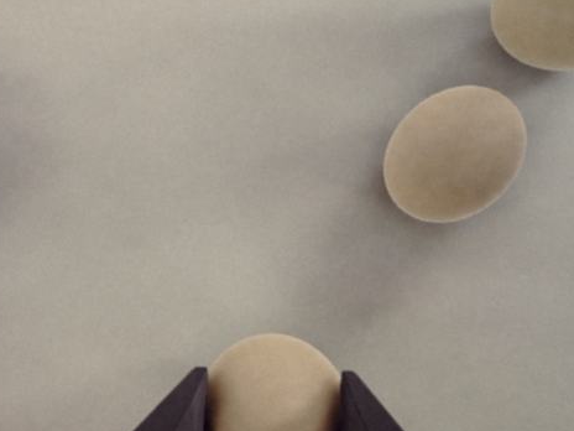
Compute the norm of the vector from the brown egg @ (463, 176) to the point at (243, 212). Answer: 7.7 cm
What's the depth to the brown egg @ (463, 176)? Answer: 13.1 cm
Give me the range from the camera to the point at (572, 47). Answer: 15.1 cm
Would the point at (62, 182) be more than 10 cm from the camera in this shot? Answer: Yes
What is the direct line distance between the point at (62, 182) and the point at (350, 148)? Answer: 11.0 cm
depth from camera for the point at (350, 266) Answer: 16.2 cm
